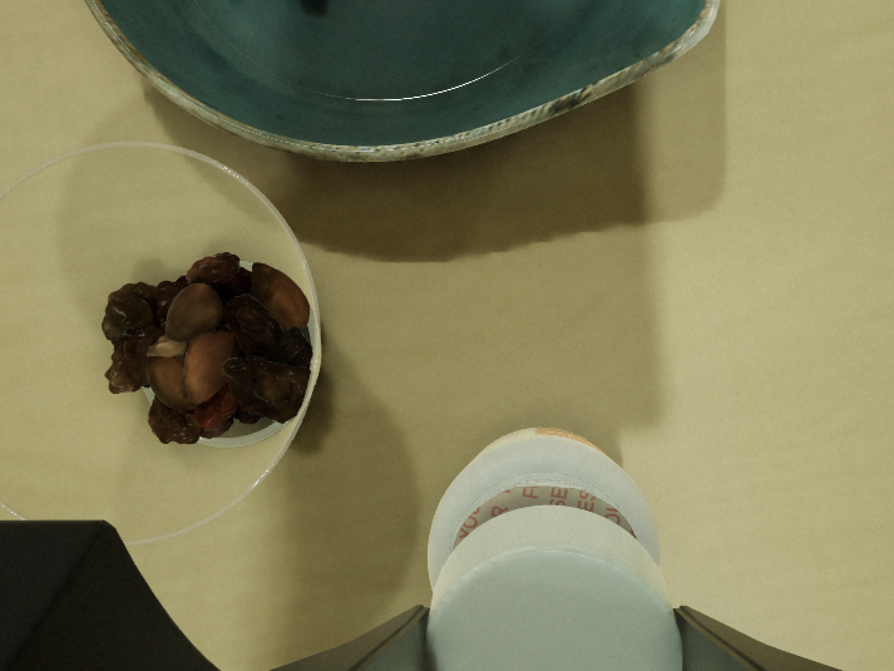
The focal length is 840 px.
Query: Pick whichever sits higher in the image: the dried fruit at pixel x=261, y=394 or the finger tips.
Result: the dried fruit at pixel x=261, y=394
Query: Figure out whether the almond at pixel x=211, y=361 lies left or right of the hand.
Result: left
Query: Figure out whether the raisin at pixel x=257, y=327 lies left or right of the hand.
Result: left
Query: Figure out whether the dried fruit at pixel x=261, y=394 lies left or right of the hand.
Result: left
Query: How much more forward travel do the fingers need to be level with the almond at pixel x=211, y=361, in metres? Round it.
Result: 0.09
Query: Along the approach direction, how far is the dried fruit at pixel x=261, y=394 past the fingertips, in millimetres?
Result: 82
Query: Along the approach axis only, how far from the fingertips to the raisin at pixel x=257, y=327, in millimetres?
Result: 91
